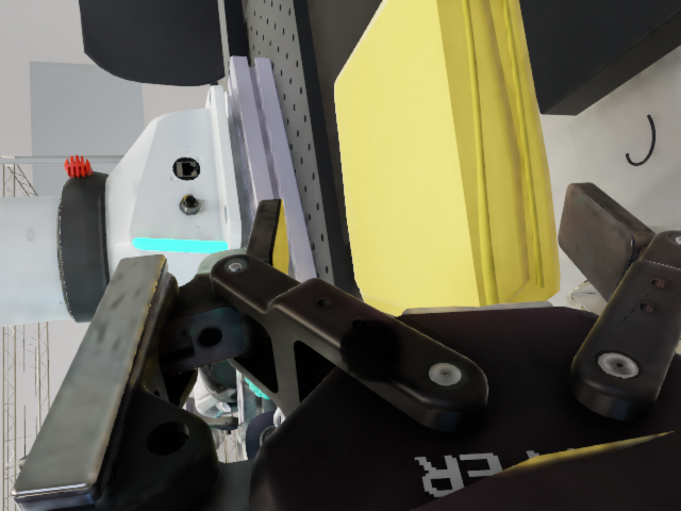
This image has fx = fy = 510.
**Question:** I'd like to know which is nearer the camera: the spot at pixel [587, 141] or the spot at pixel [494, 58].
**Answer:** The spot at pixel [494, 58]

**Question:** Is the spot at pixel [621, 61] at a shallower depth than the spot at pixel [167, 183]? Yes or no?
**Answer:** No

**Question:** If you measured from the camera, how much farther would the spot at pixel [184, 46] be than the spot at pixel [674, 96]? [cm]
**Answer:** 79.6 centimetres

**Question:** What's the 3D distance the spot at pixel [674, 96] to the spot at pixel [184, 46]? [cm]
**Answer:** 141.3 centimetres

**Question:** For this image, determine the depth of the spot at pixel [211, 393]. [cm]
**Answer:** 65.6 centimetres

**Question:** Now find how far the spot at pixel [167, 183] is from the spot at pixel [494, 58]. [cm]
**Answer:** 29.9 centimetres

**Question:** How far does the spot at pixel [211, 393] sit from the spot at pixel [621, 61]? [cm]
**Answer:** 80.8 centimetres

